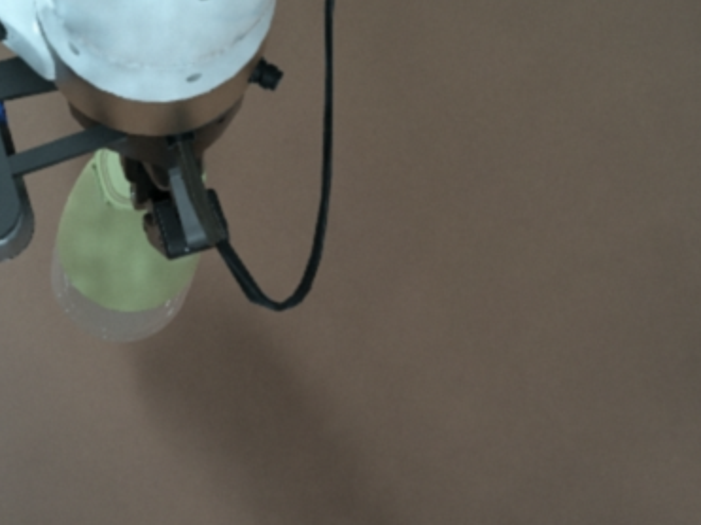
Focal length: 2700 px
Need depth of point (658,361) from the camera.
Roughly 146 centimetres from the viewpoint.

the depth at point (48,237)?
About 146 centimetres.

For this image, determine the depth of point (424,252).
Maybe 147 centimetres.

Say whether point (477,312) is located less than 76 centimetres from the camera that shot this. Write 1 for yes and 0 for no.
0

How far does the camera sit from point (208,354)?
145 centimetres, roughly.

